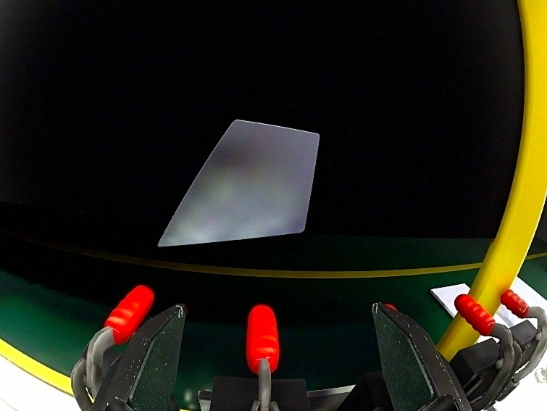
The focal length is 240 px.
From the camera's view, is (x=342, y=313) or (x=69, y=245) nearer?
(x=342, y=313)

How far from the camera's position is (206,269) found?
646 millimetres

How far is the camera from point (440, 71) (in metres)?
0.14

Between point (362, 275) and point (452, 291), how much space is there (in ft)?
1.06

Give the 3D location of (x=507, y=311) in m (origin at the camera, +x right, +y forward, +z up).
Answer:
(0.743, 0.454, -0.335)

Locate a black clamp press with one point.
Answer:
(491, 367)

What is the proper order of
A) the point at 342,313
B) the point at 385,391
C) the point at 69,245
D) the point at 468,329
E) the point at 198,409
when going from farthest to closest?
the point at 69,245
the point at 342,313
the point at 198,409
the point at 468,329
the point at 385,391

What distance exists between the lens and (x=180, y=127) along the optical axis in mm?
146

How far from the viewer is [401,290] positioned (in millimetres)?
638

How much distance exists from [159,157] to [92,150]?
59 mm

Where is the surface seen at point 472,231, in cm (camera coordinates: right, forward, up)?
(21.9, 20.3, -2.9)

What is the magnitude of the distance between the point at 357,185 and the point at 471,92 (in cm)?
15.0

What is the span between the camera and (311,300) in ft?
1.91

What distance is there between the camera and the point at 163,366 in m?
0.07

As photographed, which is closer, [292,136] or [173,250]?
[292,136]

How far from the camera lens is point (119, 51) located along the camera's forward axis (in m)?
0.12

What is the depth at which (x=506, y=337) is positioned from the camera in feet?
0.38

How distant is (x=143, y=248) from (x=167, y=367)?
0.73 metres
